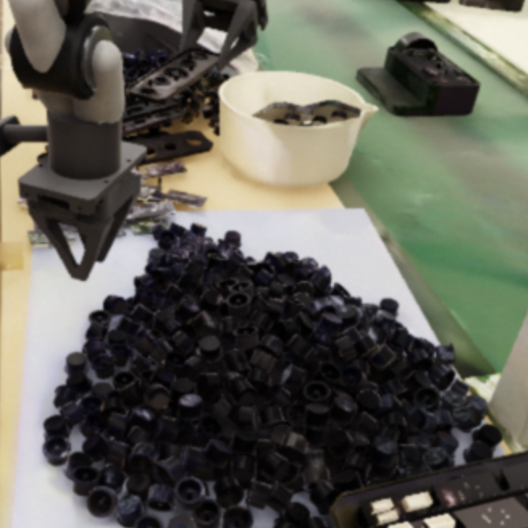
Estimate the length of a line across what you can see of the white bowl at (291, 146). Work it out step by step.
Actual span ≈ 17.3 cm
Edge pixels: (220, 129), (362, 129)
Apparent span = 362 - 220 = 142 px
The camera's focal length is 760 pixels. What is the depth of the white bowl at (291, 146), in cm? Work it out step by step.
Distance = focal length × actual span / apparent span = 760 × 17.3 / 142 = 92.6 cm
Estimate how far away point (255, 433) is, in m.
0.548
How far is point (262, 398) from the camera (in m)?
0.580
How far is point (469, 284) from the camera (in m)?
0.767
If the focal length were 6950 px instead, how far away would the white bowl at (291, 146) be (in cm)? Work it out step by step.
Distance = focal length × actual span / apparent span = 6950 × 17.3 / 142 = 846.7 cm
